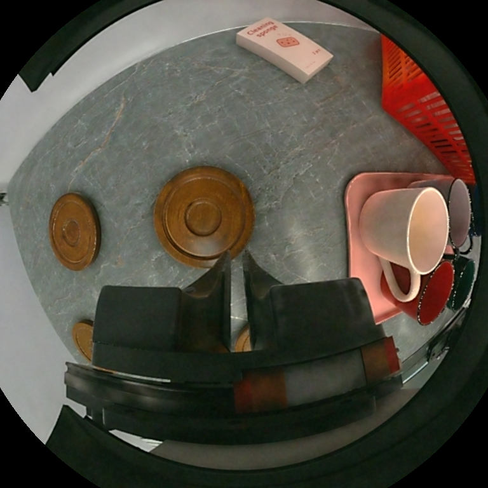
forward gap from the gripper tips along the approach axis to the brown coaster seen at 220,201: 72 millimetres.
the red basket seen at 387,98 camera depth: 168 millimetres.
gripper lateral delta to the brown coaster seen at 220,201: Left 12 millimetres.
